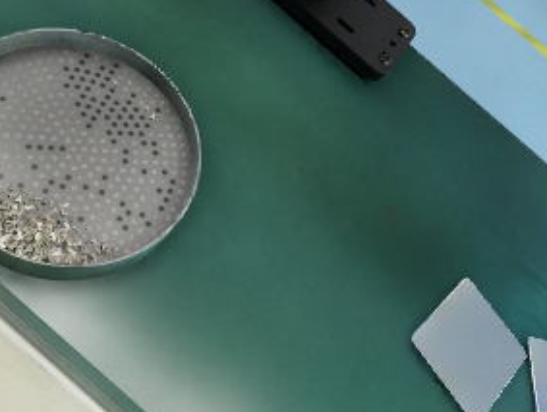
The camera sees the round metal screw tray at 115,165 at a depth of 26 centimeters.
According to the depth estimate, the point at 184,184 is 28 centimeters from the camera.
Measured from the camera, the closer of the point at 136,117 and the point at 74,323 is the point at 74,323.
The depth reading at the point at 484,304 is 35 centimeters.
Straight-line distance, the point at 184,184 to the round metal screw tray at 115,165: 4 centimeters.
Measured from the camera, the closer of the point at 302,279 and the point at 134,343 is the point at 134,343.
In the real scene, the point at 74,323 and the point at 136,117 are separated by 11 centimeters, point to point.
